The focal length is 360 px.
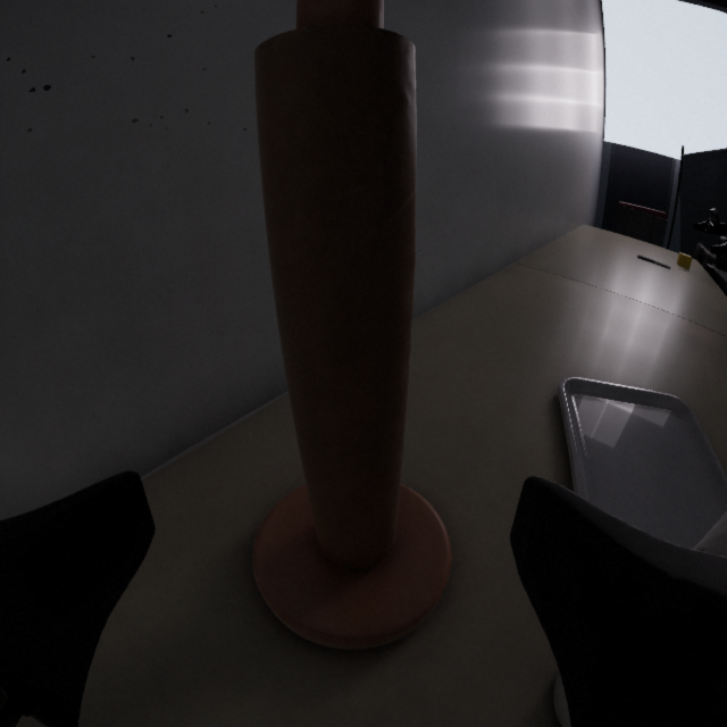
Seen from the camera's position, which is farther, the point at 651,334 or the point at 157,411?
the point at 651,334

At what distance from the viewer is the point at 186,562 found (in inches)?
8.12

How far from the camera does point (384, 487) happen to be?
15.5 cm

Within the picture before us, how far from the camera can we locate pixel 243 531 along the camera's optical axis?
0.235 m

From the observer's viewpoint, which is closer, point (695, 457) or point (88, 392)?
point (88, 392)

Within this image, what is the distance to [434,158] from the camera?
0.435m

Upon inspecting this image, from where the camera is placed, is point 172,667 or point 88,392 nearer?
point 172,667

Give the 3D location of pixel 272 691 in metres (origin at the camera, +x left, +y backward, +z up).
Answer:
(0.051, -0.137, -0.184)

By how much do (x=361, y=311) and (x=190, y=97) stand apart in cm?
23.5

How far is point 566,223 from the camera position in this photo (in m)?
1.235

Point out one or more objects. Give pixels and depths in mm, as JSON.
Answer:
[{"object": "brown cardboard tube", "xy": [351, 186], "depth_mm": 86}, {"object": "wooden paper towel holder", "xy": [317, 594], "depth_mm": 176}]

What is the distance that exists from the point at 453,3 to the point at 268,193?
1.868 ft

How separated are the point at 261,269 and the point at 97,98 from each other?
0.202 metres

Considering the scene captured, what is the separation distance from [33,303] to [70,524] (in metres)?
0.203

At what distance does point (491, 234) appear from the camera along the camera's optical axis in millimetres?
659

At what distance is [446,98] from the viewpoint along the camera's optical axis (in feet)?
1.333

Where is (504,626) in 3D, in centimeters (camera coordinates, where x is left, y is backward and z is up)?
(-8.7, -16.8, -16.3)

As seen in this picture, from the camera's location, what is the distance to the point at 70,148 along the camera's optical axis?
0.145 meters
